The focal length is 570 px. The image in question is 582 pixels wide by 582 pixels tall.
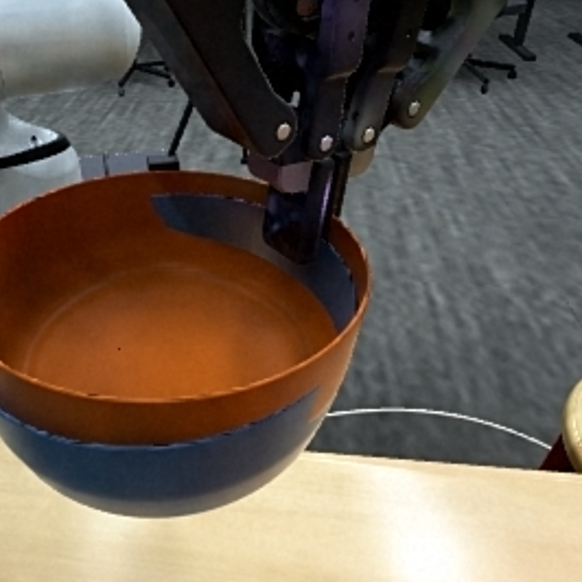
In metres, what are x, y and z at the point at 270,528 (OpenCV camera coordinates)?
(-0.015, 0.116, 0.287)

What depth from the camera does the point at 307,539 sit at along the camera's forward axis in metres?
0.28

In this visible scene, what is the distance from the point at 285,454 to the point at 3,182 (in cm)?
43.7

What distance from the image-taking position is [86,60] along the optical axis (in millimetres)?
445

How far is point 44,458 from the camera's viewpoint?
13.0 centimetres

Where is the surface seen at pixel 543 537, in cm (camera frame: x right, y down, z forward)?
(11.2, 11.6, 30.2)

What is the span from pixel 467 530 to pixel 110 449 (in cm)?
22.9

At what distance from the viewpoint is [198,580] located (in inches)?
10.30

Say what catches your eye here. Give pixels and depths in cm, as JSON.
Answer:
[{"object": "blue bowl", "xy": [141, 493], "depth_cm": 13.5}, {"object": "orange bowl", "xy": [68, 263], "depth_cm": 20.4}]

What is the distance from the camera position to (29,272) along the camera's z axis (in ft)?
0.62

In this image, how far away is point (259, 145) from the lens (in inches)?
5.84

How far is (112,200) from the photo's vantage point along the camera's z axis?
207 millimetres

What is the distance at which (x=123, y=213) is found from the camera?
212 mm

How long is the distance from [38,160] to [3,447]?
28.4cm
